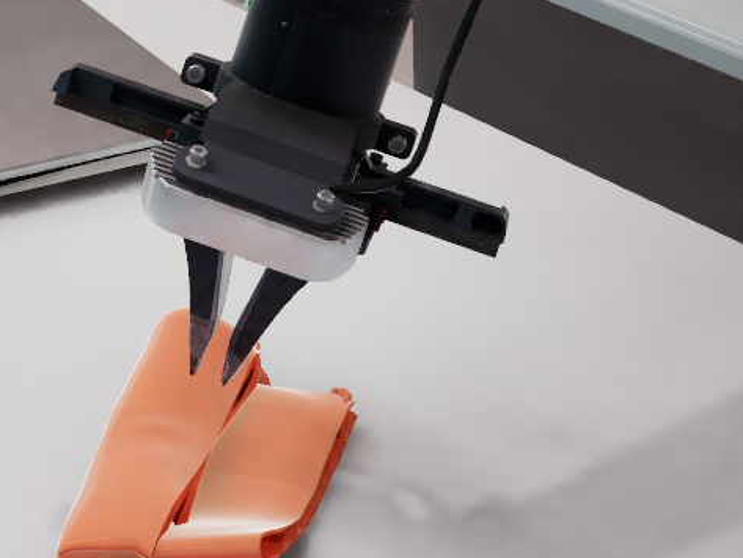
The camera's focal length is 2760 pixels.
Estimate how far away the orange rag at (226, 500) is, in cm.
102.1
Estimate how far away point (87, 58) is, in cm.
135.2
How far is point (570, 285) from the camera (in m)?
1.201
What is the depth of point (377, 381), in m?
1.127
